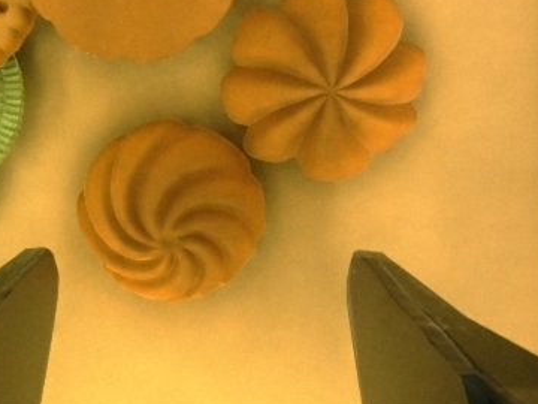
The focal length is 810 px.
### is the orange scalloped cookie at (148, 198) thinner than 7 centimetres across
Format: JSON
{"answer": true}

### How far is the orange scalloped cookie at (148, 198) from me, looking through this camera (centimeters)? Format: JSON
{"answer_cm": 17.0}

